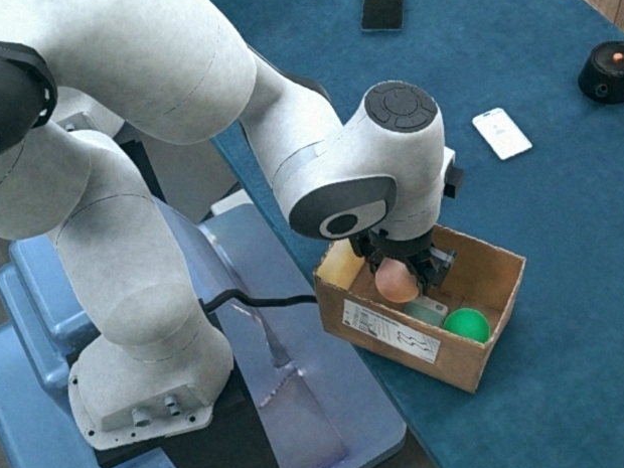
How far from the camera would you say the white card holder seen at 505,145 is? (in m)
1.285 meters.

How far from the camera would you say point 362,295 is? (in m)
1.157 meters.

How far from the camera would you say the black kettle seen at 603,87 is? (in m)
1.286 meters.

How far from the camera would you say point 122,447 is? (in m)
1.045 meters.

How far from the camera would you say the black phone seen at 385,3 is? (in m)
1.477 meters.

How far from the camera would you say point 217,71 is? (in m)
0.586 meters.

